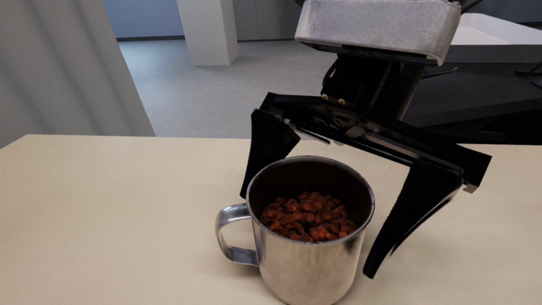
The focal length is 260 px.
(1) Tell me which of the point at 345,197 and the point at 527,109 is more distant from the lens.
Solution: point at 527,109
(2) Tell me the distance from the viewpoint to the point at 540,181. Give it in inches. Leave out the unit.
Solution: 10.9
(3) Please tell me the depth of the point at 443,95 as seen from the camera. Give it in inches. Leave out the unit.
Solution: 15.1
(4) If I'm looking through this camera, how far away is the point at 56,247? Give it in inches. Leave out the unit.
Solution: 9.5
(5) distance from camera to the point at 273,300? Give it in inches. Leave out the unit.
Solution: 7.5
